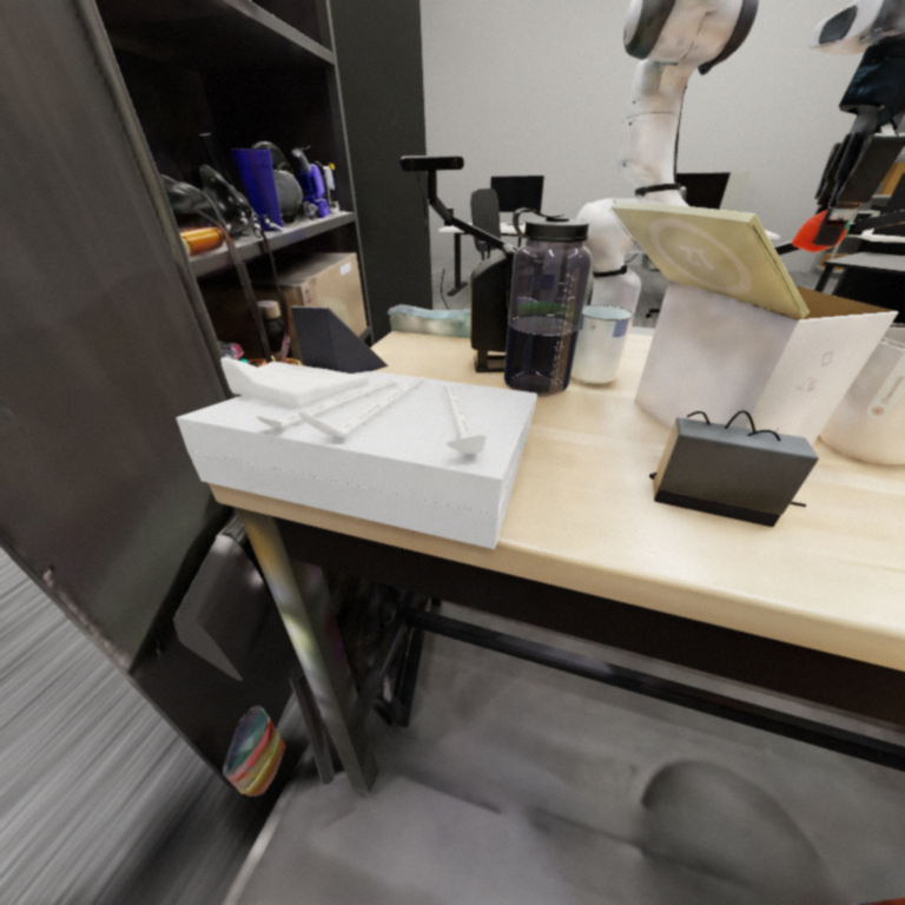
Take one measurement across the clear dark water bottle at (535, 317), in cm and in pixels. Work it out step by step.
True size ≈ 8.8 cm
Edge pixels: (509, 315), (580, 321)
Size in pixels = √((580 − 509)² + (321 − 315)²) = 71 px
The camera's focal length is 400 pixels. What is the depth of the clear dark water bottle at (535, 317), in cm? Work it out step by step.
Depth = focal length × true size / size in pixels = 400 × 8.8 / 71 = 49.6 cm
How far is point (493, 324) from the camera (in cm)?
57.4
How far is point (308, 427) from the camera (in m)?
0.356
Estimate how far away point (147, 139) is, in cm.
103.9
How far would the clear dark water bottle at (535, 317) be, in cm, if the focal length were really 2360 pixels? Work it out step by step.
Depth = focal length × true size / size in pixels = 2360 × 8.8 / 71 = 292.5 cm
